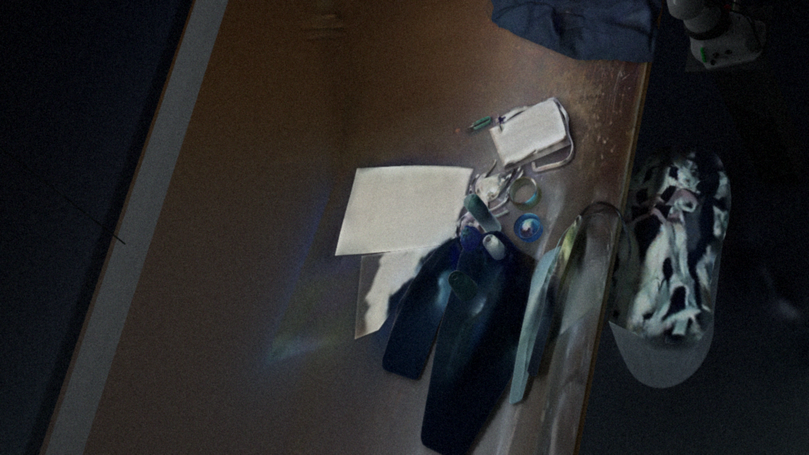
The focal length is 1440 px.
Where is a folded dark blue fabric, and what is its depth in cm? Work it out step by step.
Position in the image: (409, 316)
Endpoints: (396, 374), (446, 241)
Span in pixels = sqrt((446 - 396)^2 + (374 - 241)^2) = 142 px
True span ≈ 43.2 cm
Depth = focal length * true span / span in pixels = 1440 * 43.2 / 142 = 438.1 cm
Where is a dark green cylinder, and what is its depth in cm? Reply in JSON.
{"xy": [465, 289], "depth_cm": 418.9}
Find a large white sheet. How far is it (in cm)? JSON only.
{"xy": [389, 207], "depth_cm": 457.3}
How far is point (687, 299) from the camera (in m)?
4.20
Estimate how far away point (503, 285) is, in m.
4.21
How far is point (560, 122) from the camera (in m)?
4.41
